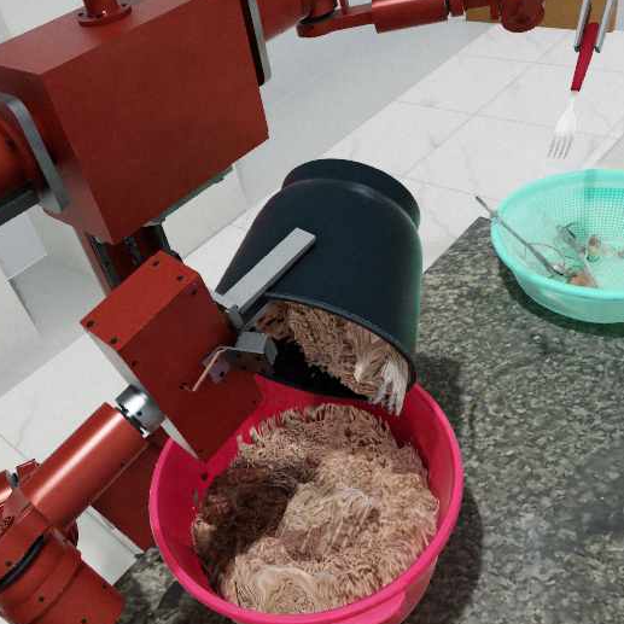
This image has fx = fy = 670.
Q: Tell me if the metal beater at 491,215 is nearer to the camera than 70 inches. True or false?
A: True.
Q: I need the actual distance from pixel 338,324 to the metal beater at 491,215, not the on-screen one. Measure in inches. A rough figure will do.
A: 16
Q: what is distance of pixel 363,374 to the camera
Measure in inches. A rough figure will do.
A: 22
